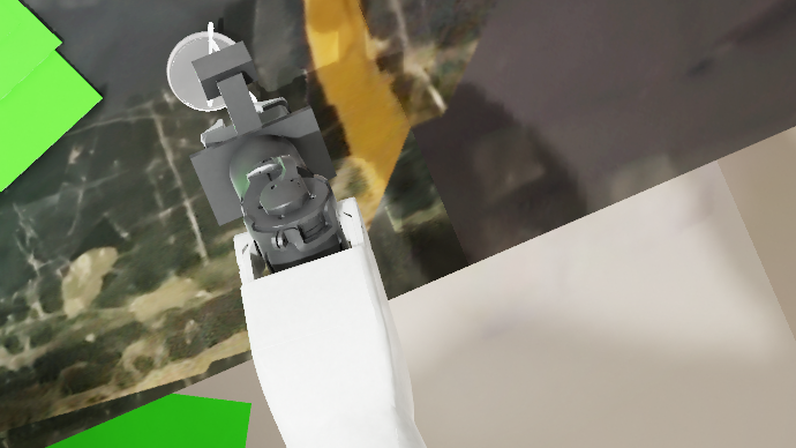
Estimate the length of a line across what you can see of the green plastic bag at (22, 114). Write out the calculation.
True size ~ 5.9 cm
Edges: (4, 95), (51, 145)
Size in pixels = sqrt((51 - 4)**2 + (145 - 95)**2) = 69 px
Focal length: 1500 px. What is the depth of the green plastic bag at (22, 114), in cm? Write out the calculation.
Depth = focal length * true size / size in pixels = 1500 * 5.9 / 69 = 128.3 cm
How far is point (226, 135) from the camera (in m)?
1.185
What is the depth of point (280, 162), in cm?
109.6
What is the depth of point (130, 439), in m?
2.037
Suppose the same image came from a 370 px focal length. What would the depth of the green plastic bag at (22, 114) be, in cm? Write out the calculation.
Depth = focal length * true size / size in pixels = 370 * 5.9 / 69 = 31.6 cm
